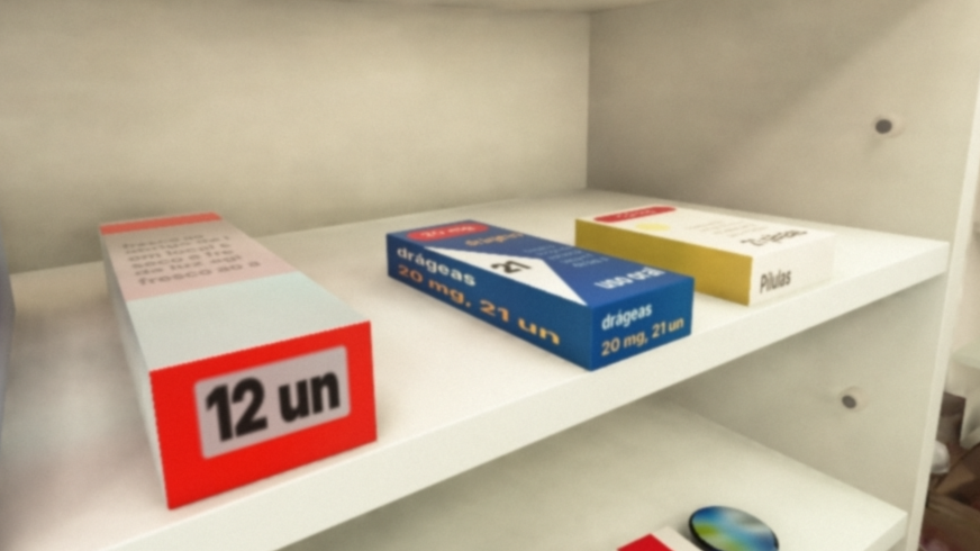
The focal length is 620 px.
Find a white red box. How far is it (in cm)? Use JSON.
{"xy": [220, 382], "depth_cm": 12.0}
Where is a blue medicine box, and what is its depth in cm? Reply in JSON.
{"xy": [535, 283], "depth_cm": 18.7}
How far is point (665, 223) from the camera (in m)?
0.27
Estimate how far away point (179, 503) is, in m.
0.12
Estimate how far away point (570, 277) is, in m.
0.19
